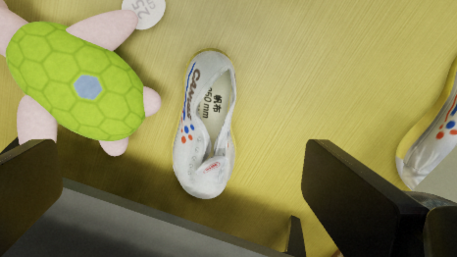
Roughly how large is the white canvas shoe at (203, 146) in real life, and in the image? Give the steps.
Actual span ≈ 23.3 cm
Edges: (203, 49), (203, 199)
Span in pixels = 199 - 49 = 150 px
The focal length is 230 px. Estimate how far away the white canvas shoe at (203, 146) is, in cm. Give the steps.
Depth = focal length × actual span / span in pixels = 230 × 23.3 / 150 = 35.7 cm
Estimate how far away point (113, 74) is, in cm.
26.3
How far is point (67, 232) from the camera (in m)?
0.29
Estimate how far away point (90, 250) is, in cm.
30.1
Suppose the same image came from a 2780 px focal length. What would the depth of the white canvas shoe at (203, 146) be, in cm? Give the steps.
Depth = focal length × actual span / span in pixels = 2780 × 23.3 / 150 = 431.8 cm
